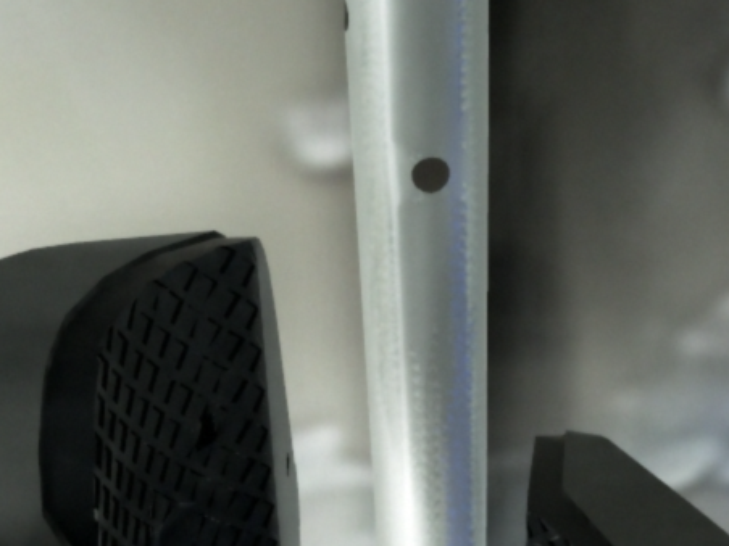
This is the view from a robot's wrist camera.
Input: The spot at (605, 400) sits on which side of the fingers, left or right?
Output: Right
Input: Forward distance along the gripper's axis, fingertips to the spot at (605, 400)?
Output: 15 millimeters
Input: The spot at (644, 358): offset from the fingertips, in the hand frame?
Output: 22 millimeters right, 7 millimeters up and 14 millimeters forward
